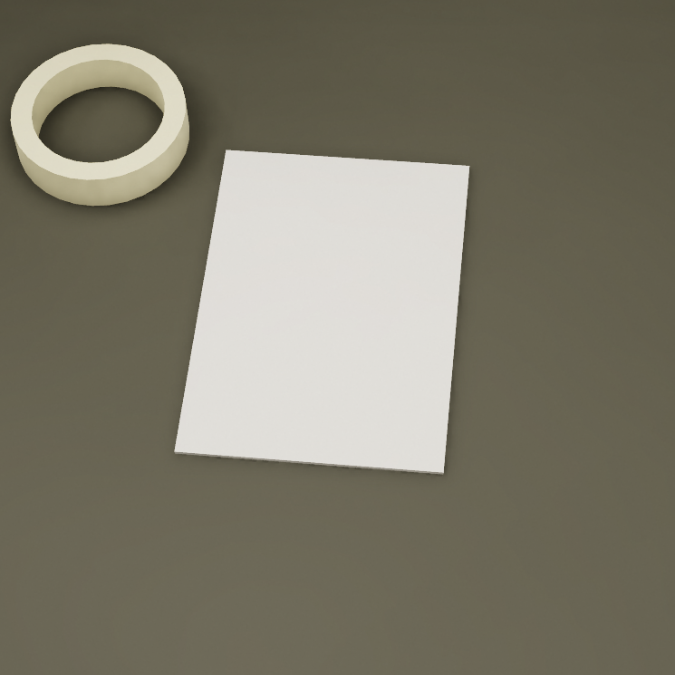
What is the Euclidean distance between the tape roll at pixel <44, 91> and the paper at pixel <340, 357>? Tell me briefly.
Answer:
Around 10 in, point to point.
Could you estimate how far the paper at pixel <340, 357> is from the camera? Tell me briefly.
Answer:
About 41 in.
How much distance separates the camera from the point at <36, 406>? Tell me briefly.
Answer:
Maybe 41 in.
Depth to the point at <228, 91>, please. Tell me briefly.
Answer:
It's roughly 45 in from the lens.
